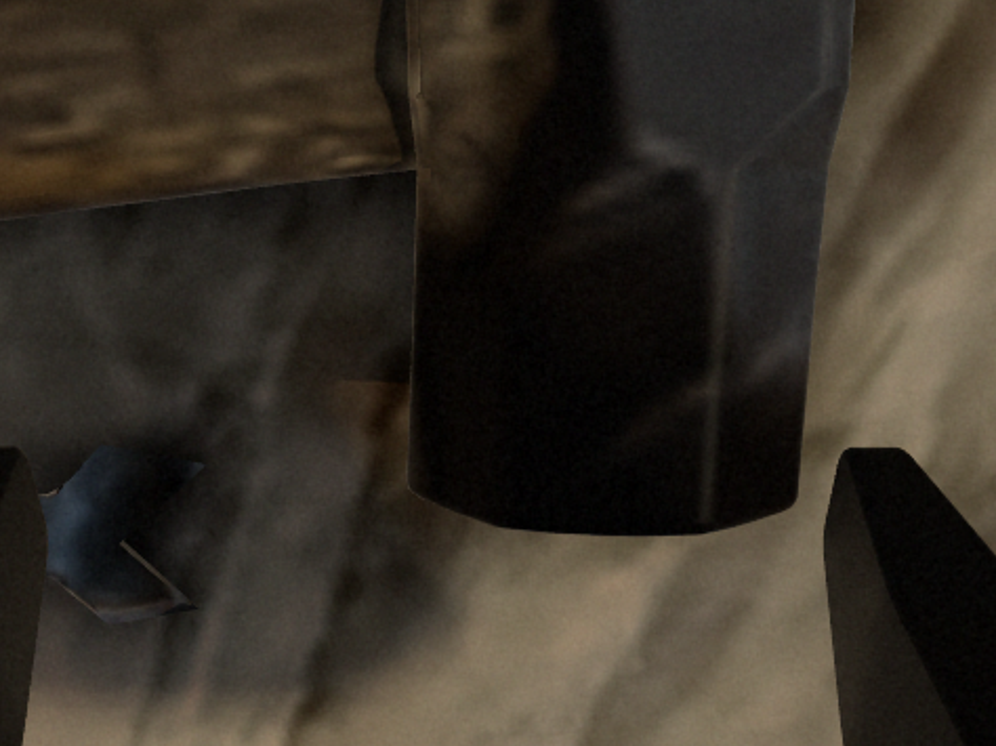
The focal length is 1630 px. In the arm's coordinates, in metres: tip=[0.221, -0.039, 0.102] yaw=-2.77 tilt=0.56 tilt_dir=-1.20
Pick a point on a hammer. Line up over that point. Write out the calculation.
Hammer: pixel (614, 108)
Where the gripper would land: (446, 381)
Gap right in the image: about 0.014 m
Gap up in the image: about 0.025 m
Image right, in the arm's axes = (cos(yaw), sin(yaw)) = (cos(-2.77), sin(-2.77)) = (-0.932, -0.363)
Image up, in the arm's axes = (-sin(yaw), cos(yaw)) = (0.363, -0.932)
Move = gap right * image right + gap up * image up = 0.014 * (-0.932, -0.363) + 0.025 * (0.363, -0.932) = (-0.004, -0.028) m
Goal = tip + move = (0.221, -0.039) + (-0.004, -0.028) = (0.217, -0.067) m
Length of the move = sqrt((-0.004)^2 + (-0.028)^2) = 0.028 m
Lined up to begin with (within 0.02 m)? 0.028 >= 0.02, so no
